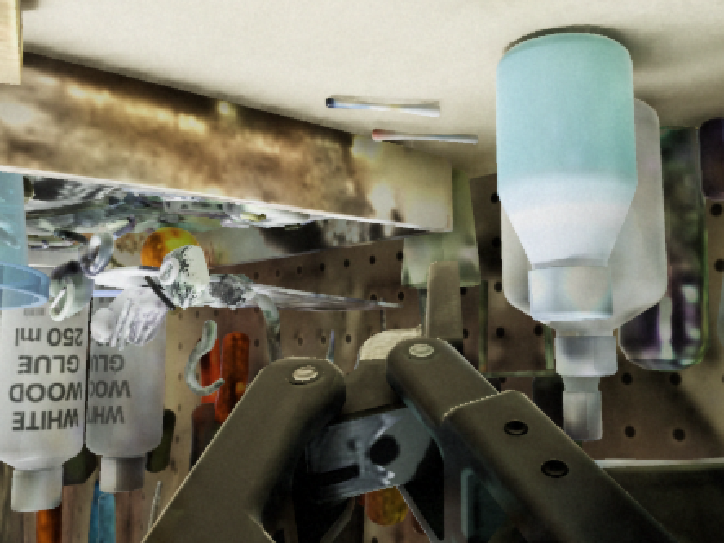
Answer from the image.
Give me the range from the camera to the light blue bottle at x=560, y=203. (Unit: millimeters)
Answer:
~203 millimeters
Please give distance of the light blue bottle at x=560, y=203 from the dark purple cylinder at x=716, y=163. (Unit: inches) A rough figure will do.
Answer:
~4 inches
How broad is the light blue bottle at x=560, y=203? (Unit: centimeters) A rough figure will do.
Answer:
~4 centimeters
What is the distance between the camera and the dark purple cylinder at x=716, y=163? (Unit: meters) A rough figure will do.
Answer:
~0.28 meters
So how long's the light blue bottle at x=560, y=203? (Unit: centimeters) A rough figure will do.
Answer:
~6 centimeters
